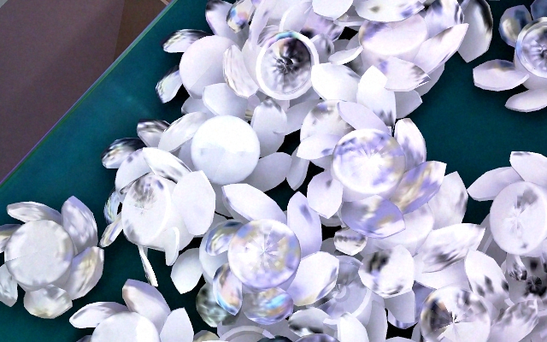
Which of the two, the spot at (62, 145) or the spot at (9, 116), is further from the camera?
spot at (9, 116)

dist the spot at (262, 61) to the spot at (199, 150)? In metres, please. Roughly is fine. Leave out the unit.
0.04

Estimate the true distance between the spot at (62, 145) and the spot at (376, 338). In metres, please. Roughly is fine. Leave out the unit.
0.16

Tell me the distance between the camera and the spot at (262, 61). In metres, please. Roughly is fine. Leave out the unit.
0.60

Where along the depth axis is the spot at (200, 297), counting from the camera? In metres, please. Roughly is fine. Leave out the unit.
0.59

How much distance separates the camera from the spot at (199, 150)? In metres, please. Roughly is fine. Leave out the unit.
0.59

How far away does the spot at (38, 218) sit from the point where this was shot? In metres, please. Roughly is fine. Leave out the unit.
0.60

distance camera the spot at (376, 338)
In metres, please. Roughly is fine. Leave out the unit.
0.56

